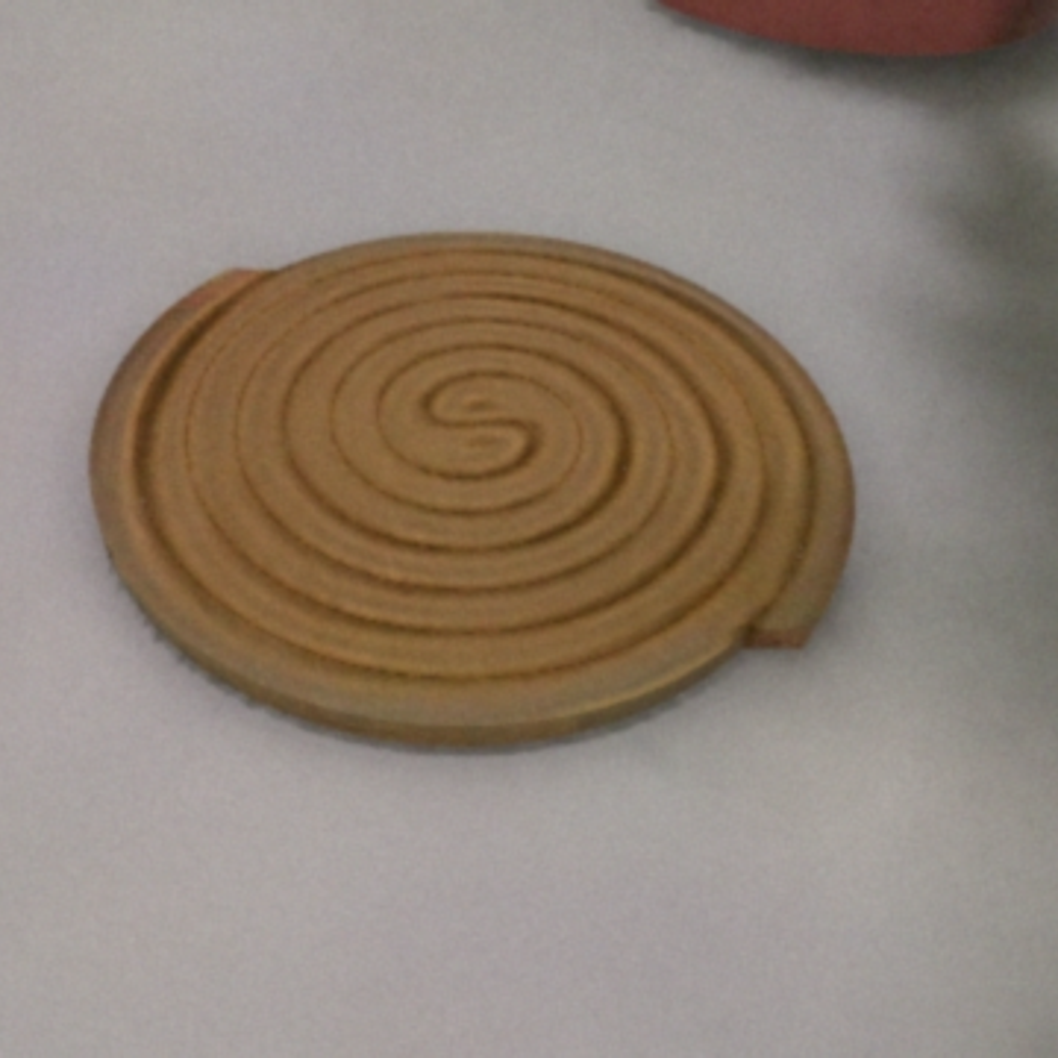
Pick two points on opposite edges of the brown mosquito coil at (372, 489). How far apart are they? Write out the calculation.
Real size ~ 11.6 cm
Endpoints: (91, 489), (854, 489)
Size in pixels = 854 - 91 = 763 px
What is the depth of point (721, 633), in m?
0.154
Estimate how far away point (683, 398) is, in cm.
18.9
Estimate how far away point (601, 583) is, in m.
0.158
